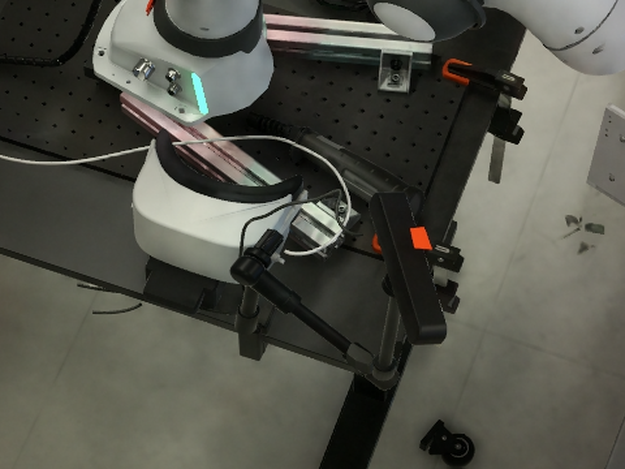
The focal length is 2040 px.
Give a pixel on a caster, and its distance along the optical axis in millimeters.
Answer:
(440,442), 3140 millimeters

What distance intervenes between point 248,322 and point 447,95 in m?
0.426

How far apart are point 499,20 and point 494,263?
747mm

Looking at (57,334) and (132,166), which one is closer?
(132,166)

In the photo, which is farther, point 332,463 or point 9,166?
point 332,463

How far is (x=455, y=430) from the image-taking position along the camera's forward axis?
317.9cm

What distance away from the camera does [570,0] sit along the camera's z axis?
1981 mm

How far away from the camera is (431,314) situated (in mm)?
2029

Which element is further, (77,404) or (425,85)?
(77,404)

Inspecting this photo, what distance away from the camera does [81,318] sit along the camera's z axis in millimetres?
3264

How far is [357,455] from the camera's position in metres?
3.067

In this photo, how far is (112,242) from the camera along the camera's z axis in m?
2.494

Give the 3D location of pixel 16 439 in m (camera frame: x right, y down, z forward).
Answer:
(-0.458, 0.317, 3.160)

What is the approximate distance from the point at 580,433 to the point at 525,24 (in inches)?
50.52

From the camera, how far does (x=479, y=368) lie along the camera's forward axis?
3232 mm

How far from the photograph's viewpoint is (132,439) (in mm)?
3163

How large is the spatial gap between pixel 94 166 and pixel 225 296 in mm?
241

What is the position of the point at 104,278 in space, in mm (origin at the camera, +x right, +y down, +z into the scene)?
(-251, 53, 2471)
